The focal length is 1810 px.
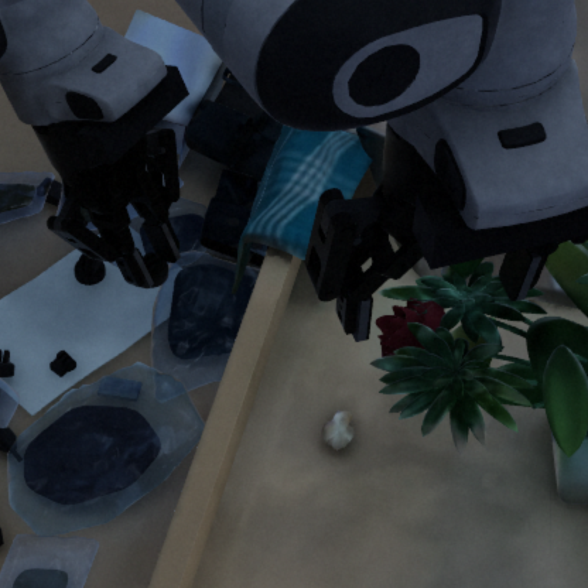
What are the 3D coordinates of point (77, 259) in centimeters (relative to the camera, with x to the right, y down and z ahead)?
(-18.8, -3.0, 156.9)

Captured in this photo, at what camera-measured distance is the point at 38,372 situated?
1.489 m

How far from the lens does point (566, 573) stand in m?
1.100

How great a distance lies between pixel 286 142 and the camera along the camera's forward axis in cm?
127.2

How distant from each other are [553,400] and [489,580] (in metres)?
0.174

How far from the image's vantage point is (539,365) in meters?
1.042

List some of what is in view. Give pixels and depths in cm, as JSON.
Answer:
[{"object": "large translucent bag", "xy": [110, 460], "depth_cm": 140.5}]

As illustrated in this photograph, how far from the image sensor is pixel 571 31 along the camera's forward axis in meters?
0.826

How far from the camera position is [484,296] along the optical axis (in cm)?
102.9

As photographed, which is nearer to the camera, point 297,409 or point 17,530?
point 297,409

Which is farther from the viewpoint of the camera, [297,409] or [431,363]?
[297,409]

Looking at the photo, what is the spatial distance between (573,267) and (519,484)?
15.1 cm

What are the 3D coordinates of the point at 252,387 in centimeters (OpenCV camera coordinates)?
(-2.6, 6.0, 115.2)

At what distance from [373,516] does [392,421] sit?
74mm

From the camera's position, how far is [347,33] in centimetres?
72.2

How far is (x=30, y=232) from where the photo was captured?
5.224 feet

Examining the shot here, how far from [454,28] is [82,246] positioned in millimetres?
705
